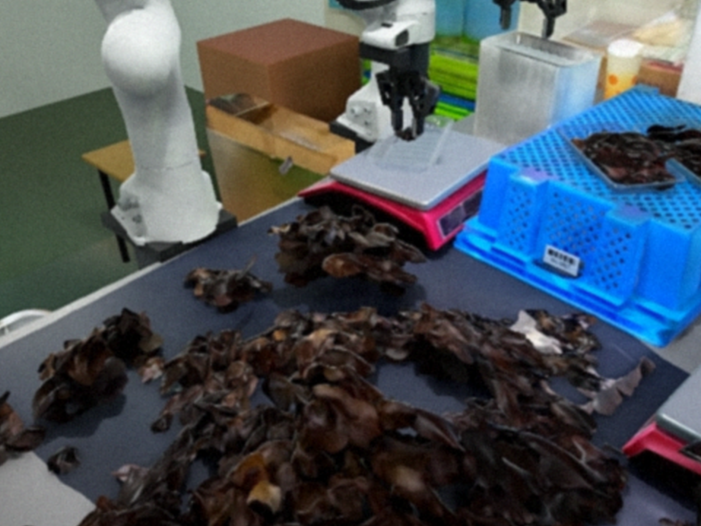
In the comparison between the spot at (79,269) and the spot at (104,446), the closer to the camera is the spot at (104,446).
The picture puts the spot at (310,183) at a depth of 2.25 m.
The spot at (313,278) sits 1.14 m from the camera.
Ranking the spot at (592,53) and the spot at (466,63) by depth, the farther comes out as the spot at (466,63).
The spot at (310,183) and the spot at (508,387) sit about 1.44 m from each other.
